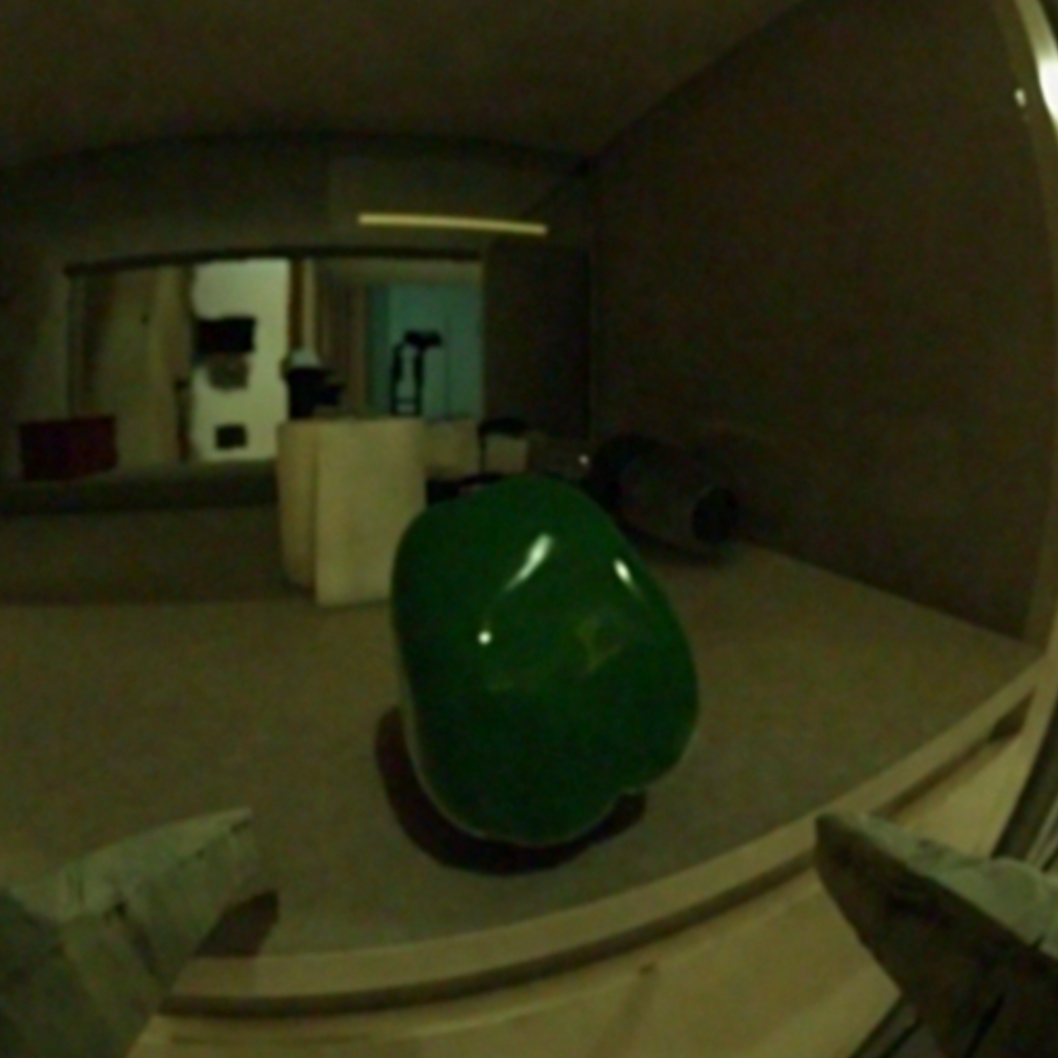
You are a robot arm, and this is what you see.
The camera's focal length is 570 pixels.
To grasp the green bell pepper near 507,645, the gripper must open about 6.4 centimeters.
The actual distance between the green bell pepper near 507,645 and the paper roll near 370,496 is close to 22.1 centimeters.
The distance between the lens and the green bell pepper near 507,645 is 10.4 centimeters.
